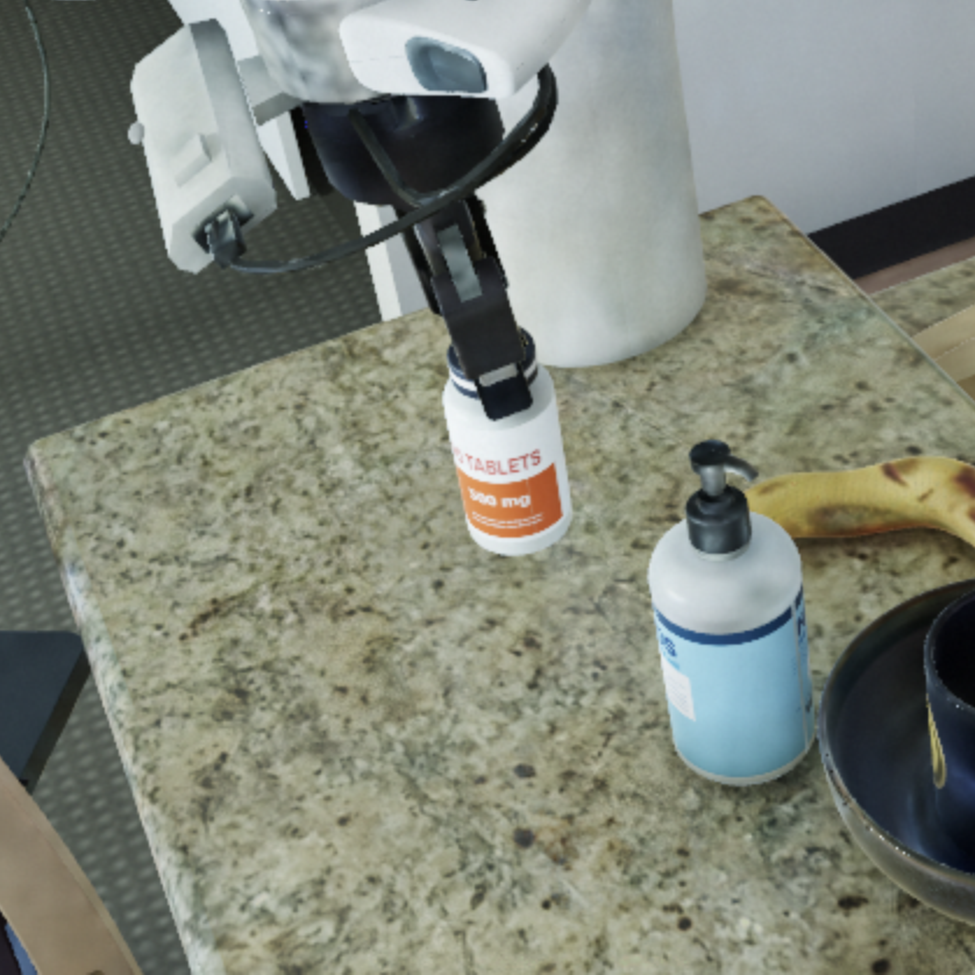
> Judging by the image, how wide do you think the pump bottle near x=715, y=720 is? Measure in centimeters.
About 6.6 cm.
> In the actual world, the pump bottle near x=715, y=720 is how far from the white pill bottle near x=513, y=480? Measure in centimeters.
About 14.2 cm.
